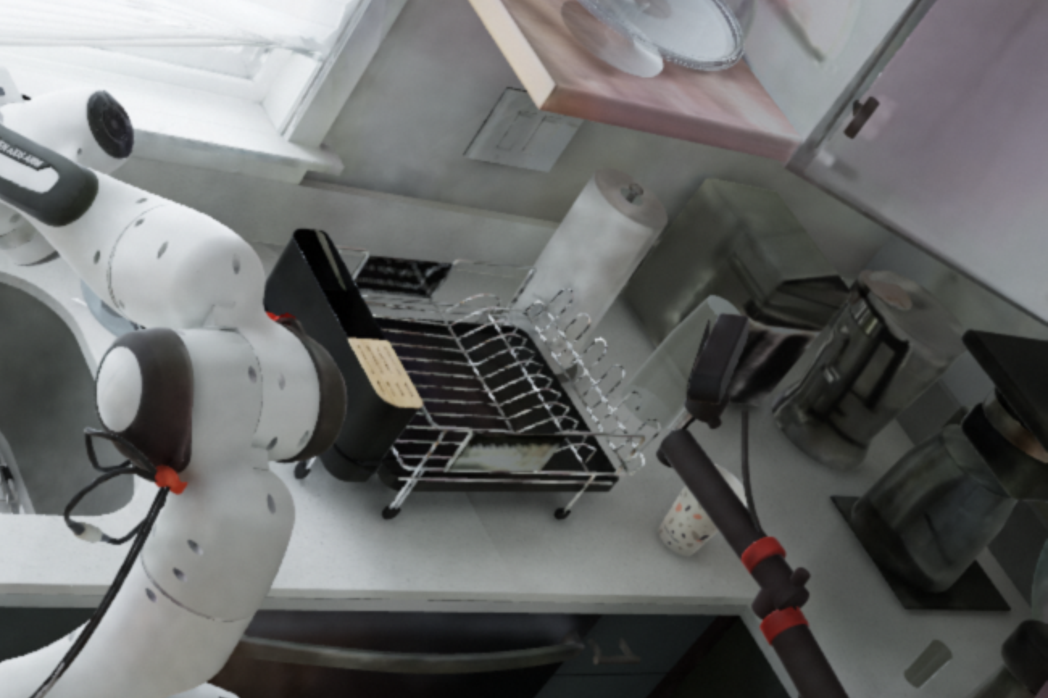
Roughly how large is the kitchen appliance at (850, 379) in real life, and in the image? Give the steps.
Physical size ≈ 31.2 cm
Opposite edges: (792, 443), (930, 293)
Apparent size = √((930 − 792)² + (443 − 293)²) = 204 px
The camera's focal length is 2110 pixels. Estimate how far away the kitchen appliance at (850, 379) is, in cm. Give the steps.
Depth = focal length × physical size ÷ apparent size = 2110 × 31.2 ÷ 204 = 322.7 cm
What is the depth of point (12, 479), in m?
2.641
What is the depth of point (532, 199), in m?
3.114
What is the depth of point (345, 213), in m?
2.945
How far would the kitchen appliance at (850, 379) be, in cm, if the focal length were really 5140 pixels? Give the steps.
Depth = focal length × physical size ÷ apparent size = 5140 × 31.2 ÷ 204 = 786.1 cm
